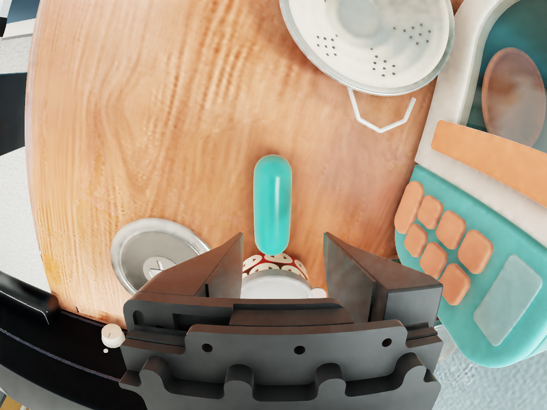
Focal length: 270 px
<question>What's nearer the camera in this picture, the silver container at column 388, row 63 or the teal capsule-shaped toy at column 271, row 242? Answer in a sentence.</question>
<answer>For the silver container at column 388, row 63 versus the teal capsule-shaped toy at column 271, row 242, closer to the camera is the silver container.</answer>
<question>I'd like to know which is nearer the camera: the stove knob at column 110, row 336 or the surface at column 147, row 120. Answer in a sentence.</question>
<answer>Between the stove knob at column 110, row 336 and the surface at column 147, row 120, the one that comes first in depth is the surface at column 147, row 120.</answer>
<question>closest to cam between the surface at column 254, row 136 and the surface at column 154, row 287? Answer in a sentence.</question>
<answer>Between the surface at column 254, row 136 and the surface at column 154, row 287, the one more in the foreground is the surface at column 154, row 287.</answer>
<question>Camera-to-surface at column 360, row 290 range, in inches? Answer in a sentence.</question>
<answer>The estimated depth of the surface at column 360, row 290 from the camera is 3.5 in.</answer>
<question>which one closer to camera, the surface at column 23, row 387 or the surface at column 380, row 277? Answer in a sentence.</question>
<answer>Of the surface at column 23, row 387 and the surface at column 380, row 277, the shallower in depth is the surface at column 380, row 277.</answer>
<question>Estimate the true distance between the silver container at column 388, row 63 and the teal capsule-shaped toy at column 271, row 242. Measure in inches. Answer in a sentence.</question>
<answer>The segment joining the silver container at column 388, row 63 and the teal capsule-shaped toy at column 271, row 242 has a length of 5.4 in.</answer>
<question>In this picture, how far from the camera is the surface at column 314, row 338, in inches? Answer in a sentence.</question>
<answer>Relative to the camera, the surface at column 314, row 338 sits at a depth of 2.1 in.</answer>
<question>How far is the stove knob at column 110, row 336 from the surface at column 154, row 287, in inches? Answer in a sentence.</question>
<answer>Measured point to point, the stove knob at column 110, row 336 and the surface at column 154, row 287 are 8.8 in apart.</answer>
